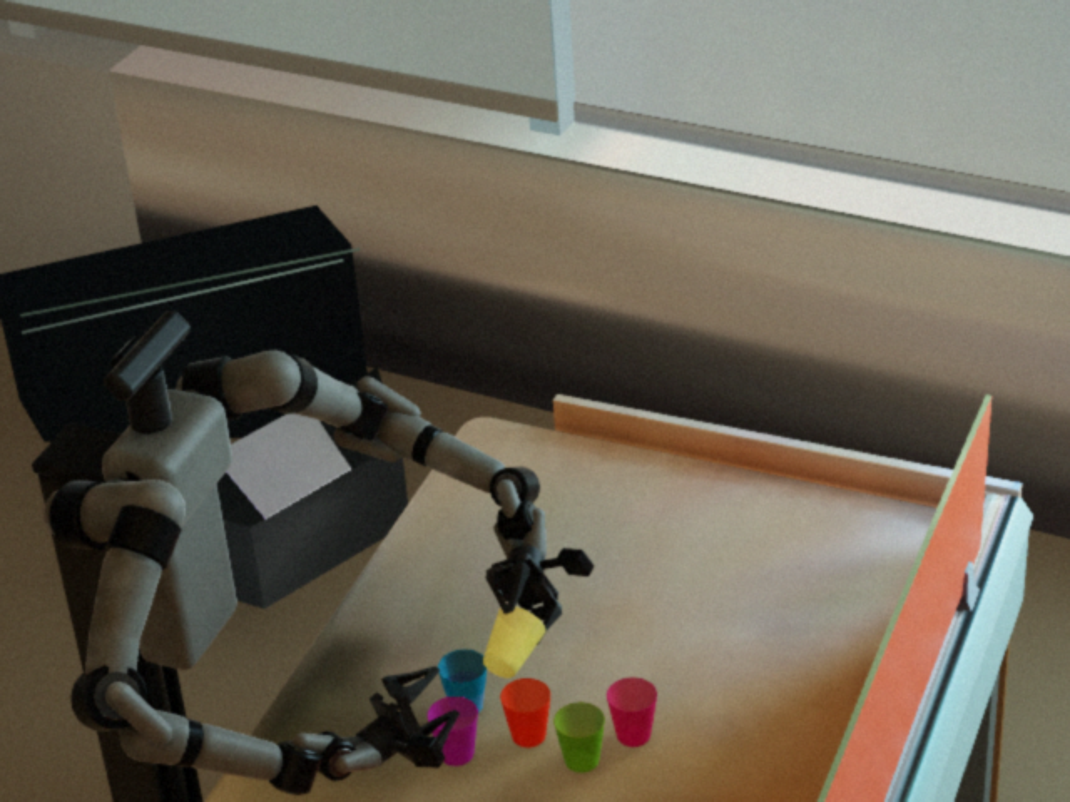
<question>What's the depth of the green plastic cup at pixel 575,724 in this frame?
[A] 2.27m
[B] 3.58m</question>
<answer>B</answer>
<question>What's the depth of the red plastic cup at pixel 522,700 in this frame?
[A] 3.63m
[B] 5.98m
[C] 9.86m</question>
<answer>A</answer>
<question>What's the depth of the yellow plastic cup at pixel 520,640 in this frame?
[A] 0.58m
[B] 1.91m
[C] 3.46m
[D] 1.05m</question>
<answer>C</answer>
<question>What's the depth of the pink plastic cup at pixel 631,692 in this frame?
[A] 3.61m
[B] 6.32m</question>
<answer>A</answer>
<question>The pink plastic cup at pixel 631,692, length end to end?
[A] 0.22m
[B] 0.11m
[C] 1.00m
[D] 0.47m</question>
<answer>B</answer>
<question>Okay, and how long is the green plastic cup at pixel 575,724?
[A] 0.06m
[B] 0.10m</question>
<answer>B</answer>
<question>what length is the red plastic cup at pixel 522,700
[A] 0.19m
[B] 0.10m</question>
<answer>B</answer>
<question>How long is it, the yellow plastic cup at pixel 520,640?
[A] 0.07m
[B] 0.10m
[C] 0.15m
[D] 0.22m</question>
<answer>B</answer>
